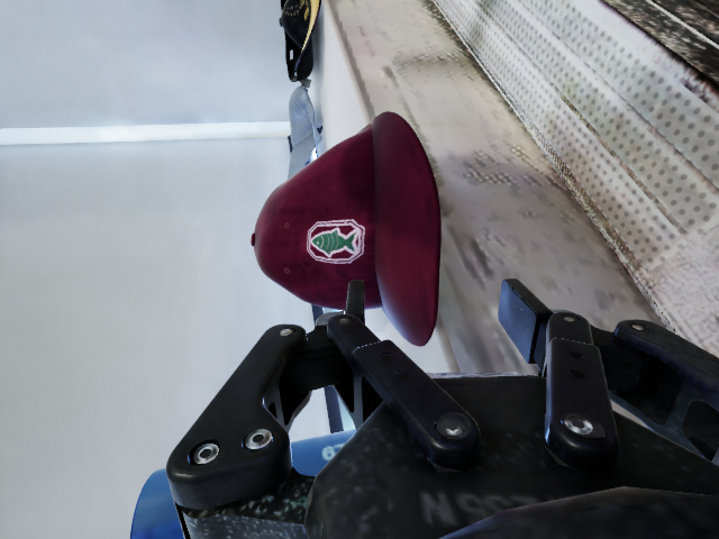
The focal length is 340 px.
Question: Along the viewing direction, how far away is the dark red cap near <330, 226> (cm)? Number only.
Answer: 28.1

Question: Need depth of point <64, 248> from the camera. Report lengths in cm. Number only.
Answer: 71.4

Question: How far back from the lens is point <573, 144> (cm)? Number only.
Answer: 30.8

Question: What depth does the camera see point <134, 144> at (cm)? Number only.
Answer: 94.5

Question: Estimate the real-world distance between the dark red cap near <330, 226> and the blue-grey cap near <303, 107>. Report lengths in cm. Number only.
Answer: 50.8

